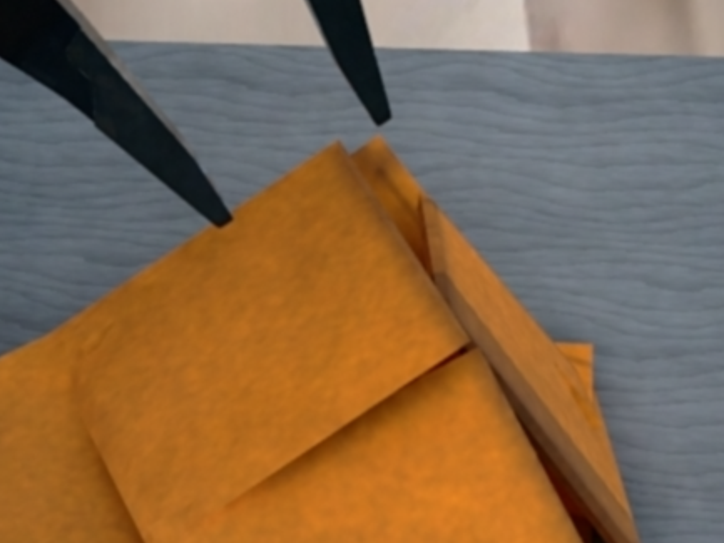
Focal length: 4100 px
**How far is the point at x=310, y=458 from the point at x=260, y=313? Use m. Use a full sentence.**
Measured in 3D, the distance from the point at x=310, y=458 to the point at x=260, y=313 is 0.040 meters.

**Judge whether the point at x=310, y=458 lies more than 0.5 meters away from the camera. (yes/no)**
yes

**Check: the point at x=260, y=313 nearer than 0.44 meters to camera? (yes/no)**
no

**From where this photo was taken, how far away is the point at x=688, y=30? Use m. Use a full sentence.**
The range from the camera to the point at x=688, y=30 is 1.105 meters.

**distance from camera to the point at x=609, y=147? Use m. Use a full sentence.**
Looking through the camera, the point at x=609, y=147 is about 0.966 meters away.

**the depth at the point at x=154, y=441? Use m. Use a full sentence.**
The point at x=154, y=441 sits 0.839 meters from the camera.

